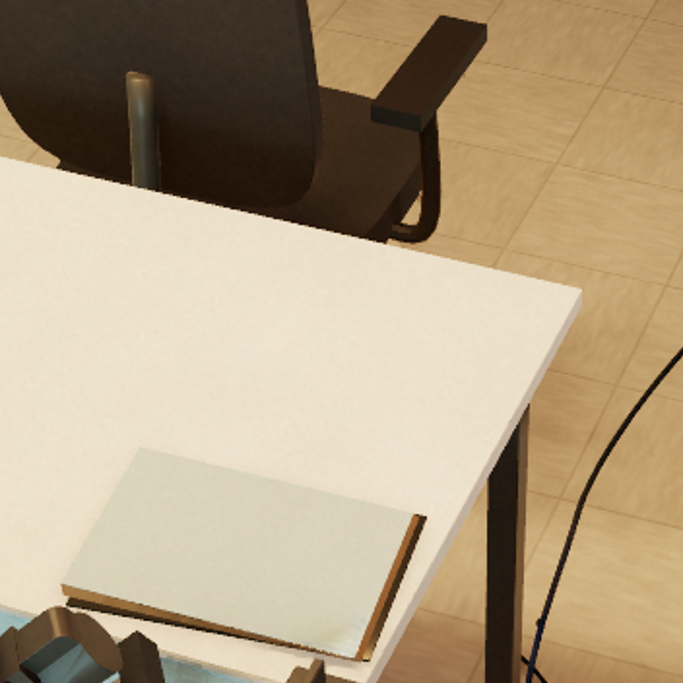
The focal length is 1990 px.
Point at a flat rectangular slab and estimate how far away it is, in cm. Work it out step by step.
Location: (200, 559)
Opposite edges: (95, 524), (395, 597)
Size in the image = √((395 − 95)² + (597 − 524)²) = 309 px
True size ≈ 31.1 cm
Depth = focal length × true size / size in the image = 1990 × 31.1 / 309 = 200.3 cm
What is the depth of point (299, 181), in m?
2.579
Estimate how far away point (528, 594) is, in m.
2.964
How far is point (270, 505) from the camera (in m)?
2.004
